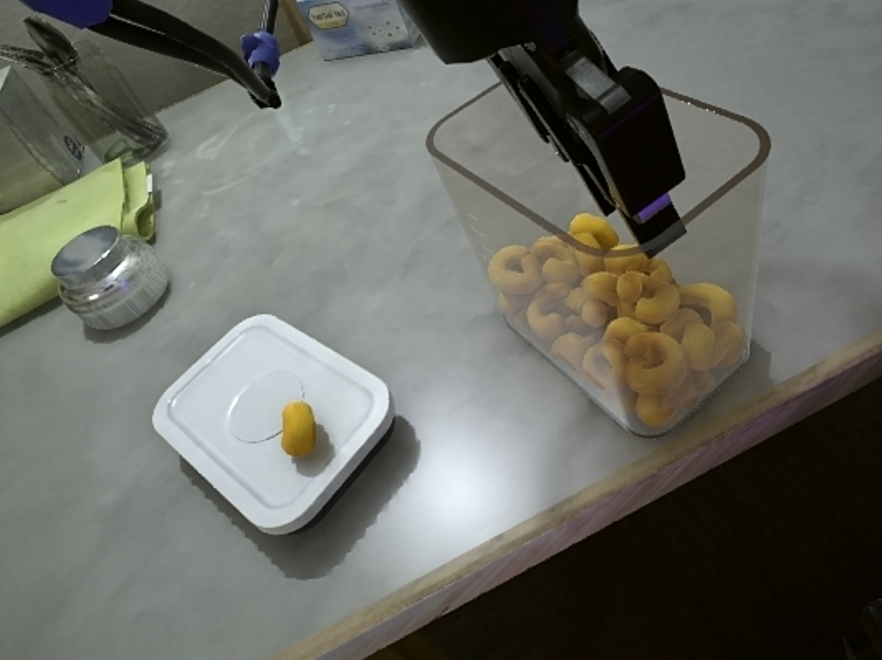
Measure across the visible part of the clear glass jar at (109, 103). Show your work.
Real span ≈ 8.0 cm
Edges: (74, 129), (134, 86)
Apparent span = sqrt((134 - 74)^2 + (129 - 86)^2) = 74 px
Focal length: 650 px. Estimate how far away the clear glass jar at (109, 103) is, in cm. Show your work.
Distance = focal length * real span / apparent span = 650 * 8.0 / 74 = 70.3 cm
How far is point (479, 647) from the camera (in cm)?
100.5
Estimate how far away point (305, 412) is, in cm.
36.3
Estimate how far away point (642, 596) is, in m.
0.992
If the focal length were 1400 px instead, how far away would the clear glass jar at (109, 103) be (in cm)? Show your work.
Distance = focal length * real span / apparent span = 1400 * 8.0 / 74 = 151.4 cm
